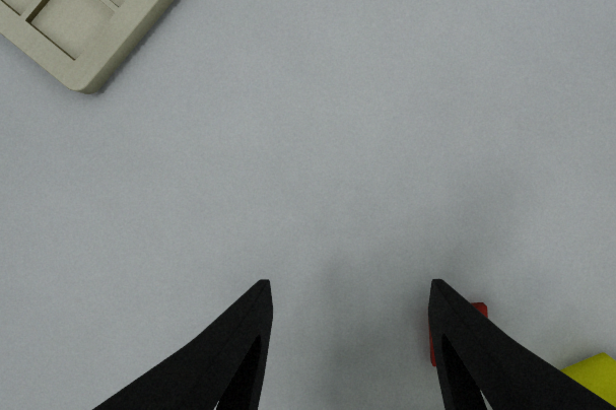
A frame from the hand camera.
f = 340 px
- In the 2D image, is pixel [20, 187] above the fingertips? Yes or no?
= Yes
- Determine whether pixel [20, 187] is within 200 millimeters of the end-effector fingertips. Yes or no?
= Yes
